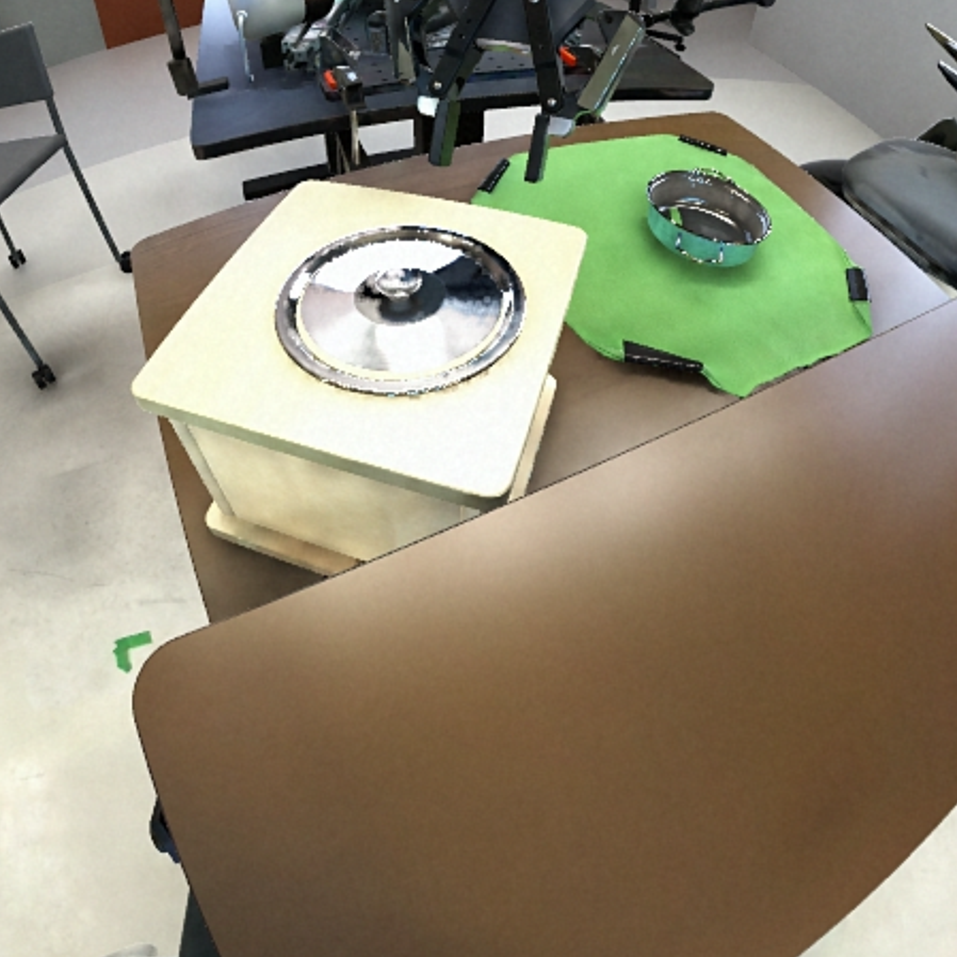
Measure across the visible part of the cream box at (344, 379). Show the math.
True size ≈ 18.4 cm
Edge pixels: (305, 568), (385, 189)
Size in the image = sqrt((385 - 305)^2 + (568 - 189)^2) = 387 px
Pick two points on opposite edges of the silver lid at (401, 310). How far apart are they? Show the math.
True size ≈ 9.7 cm
Edge pixels: (274, 310), (525, 310)
Size in the image = 525 - 274 = 251 px
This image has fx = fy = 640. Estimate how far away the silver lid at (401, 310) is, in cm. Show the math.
Distance from the camera = focal length * true size / size in the image = 640 * 9.7 / 251 = 24.7 cm
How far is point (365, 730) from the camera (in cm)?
14.0
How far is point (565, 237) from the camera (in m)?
0.270
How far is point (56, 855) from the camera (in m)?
0.751
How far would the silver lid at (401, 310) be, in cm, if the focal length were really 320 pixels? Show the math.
Distance from the camera = focal length * true size / size in the image = 320 * 9.7 / 251 = 12.4 cm
